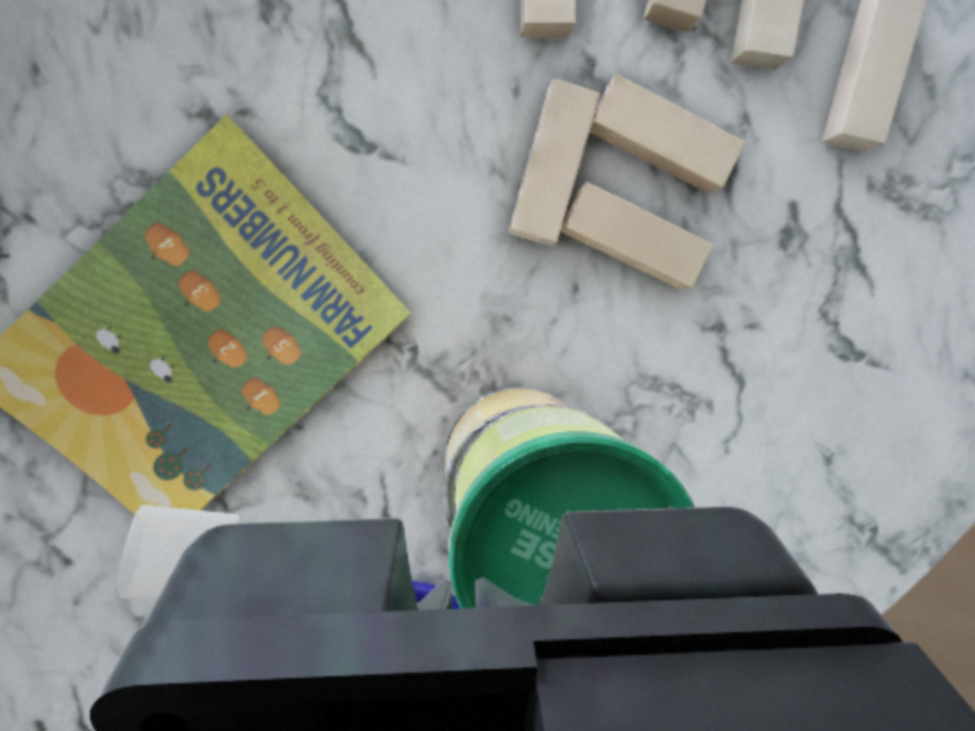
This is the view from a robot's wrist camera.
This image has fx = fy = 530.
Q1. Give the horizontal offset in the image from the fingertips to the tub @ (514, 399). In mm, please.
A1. Right: 30 millimetres.

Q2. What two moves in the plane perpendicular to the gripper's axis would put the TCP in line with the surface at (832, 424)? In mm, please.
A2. Right: 222 millimetres; down: 44 millimetres.

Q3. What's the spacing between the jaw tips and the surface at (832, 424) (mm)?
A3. 269 millimetres.

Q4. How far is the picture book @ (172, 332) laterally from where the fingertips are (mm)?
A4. Left: 147 millimetres.

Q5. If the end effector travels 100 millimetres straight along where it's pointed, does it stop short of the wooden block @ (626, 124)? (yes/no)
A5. Yes.

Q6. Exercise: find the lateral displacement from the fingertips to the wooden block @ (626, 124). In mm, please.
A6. Right: 89 millimetres.

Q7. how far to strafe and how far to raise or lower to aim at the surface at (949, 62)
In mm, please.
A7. Right: 267 millimetres; up: 138 millimetres.

